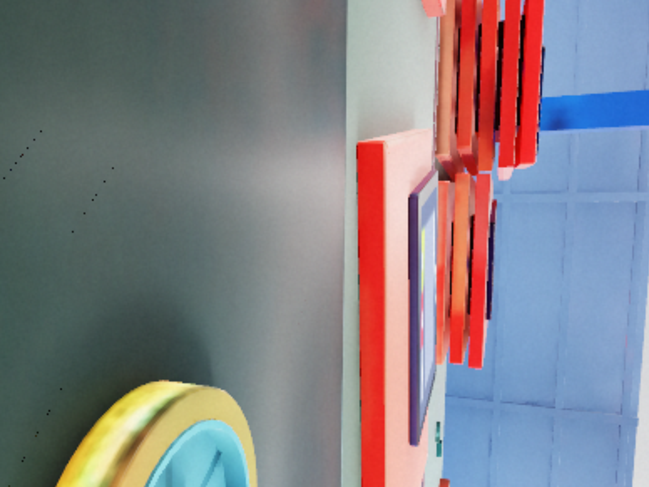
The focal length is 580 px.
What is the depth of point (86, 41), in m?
0.141
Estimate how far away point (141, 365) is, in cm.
16.9
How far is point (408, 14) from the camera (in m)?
0.586
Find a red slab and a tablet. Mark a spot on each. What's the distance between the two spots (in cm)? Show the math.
Red slab: at (489, 37), depth ≈ 81.7 cm
Tablet: at (422, 233), depth ≈ 52.1 cm
Offset across the image ≈ 35.3 cm
Depth offset = 81.7 − 52.1 = 29.6 cm
Straight-line distance = √(offset across the image² + depth offset²) = √(35.3² + 29.6²) = 46.1 cm
